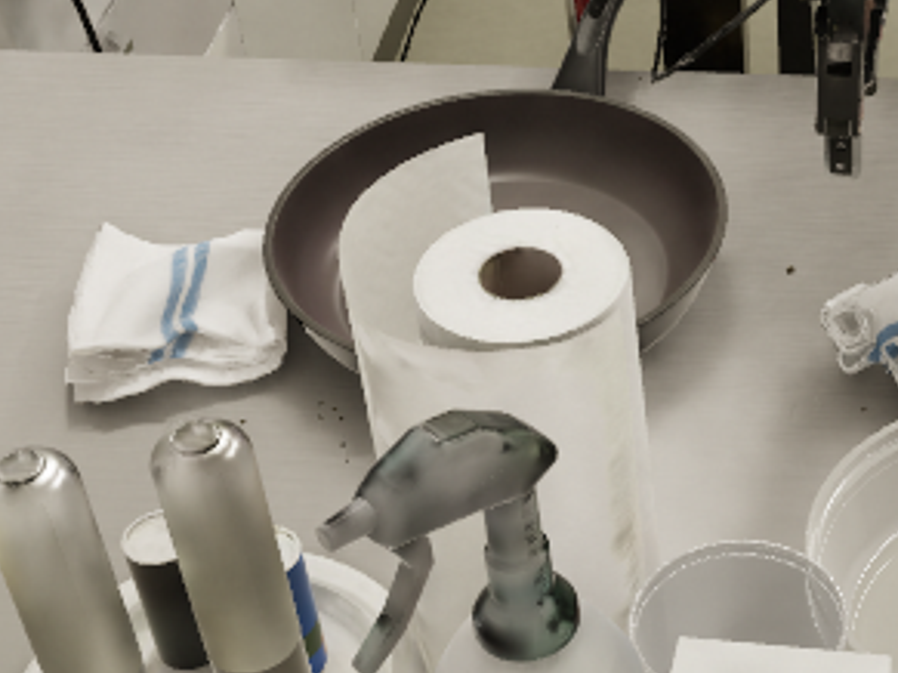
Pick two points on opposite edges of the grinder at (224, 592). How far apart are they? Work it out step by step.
Physical span: about 4.9 cm
Endpoints: (191, 602), (286, 575)
Span in the image = sqrt((286 - 191)^2 + (602 - 575)^2) = 99 px
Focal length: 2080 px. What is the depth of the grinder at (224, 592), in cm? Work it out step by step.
Distance from the camera = focal length * physical span / span in the image = 2080 * 4.9 / 99 = 102.9 cm
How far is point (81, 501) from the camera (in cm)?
100.5
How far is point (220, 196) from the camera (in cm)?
152.9
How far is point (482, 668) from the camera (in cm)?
97.8
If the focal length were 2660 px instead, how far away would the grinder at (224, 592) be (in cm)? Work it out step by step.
Distance from the camera = focal length * physical span / span in the image = 2660 * 4.9 / 99 = 131.7 cm
